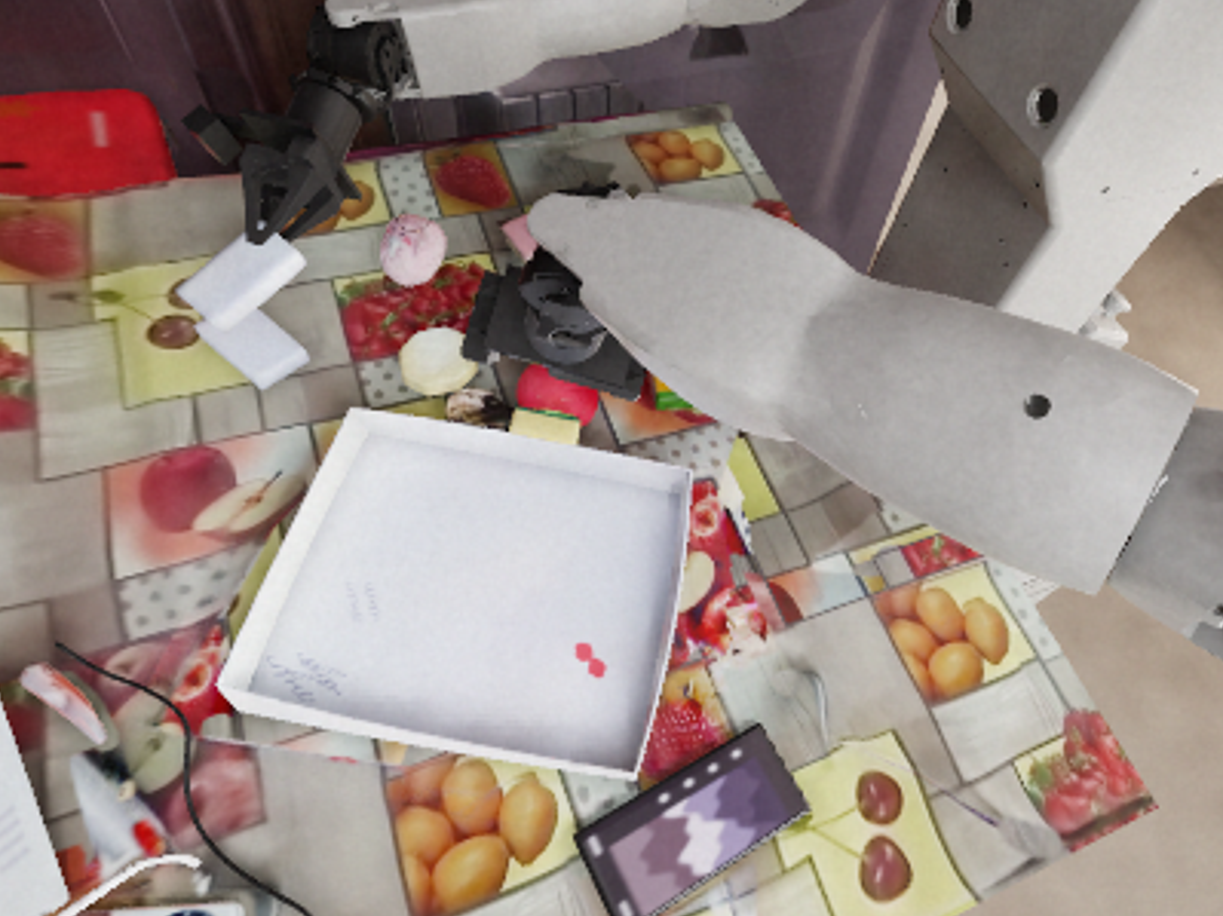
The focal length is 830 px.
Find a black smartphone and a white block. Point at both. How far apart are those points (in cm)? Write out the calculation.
Black smartphone: pixel (636, 871), depth ≈ 57.5 cm
White block: pixel (268, 271), depth ≈ 68.7 cm
Offset across the image ≈ 53.6 cm
Depth offset = 68.7 − 57.5 = 11.2 cm
Distance = √(offset across the image² + depth offset²) = √(53.6² + 11.2²) = 54.8 cm
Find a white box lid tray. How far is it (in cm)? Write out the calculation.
Location: (400, 513)
Opposite edges: (279, 553), (673, 629)
Span in pixels = √((673 − 279)² + (629 − 553)²) = 401 px
Actual span ≈ 31.5 cm
Depth = focal length × actual span / span in pixels = 830 × 31.5 / 401 = 65.2 cm
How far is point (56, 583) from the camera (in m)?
0.631
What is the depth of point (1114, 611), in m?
1.626
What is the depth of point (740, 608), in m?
0.708
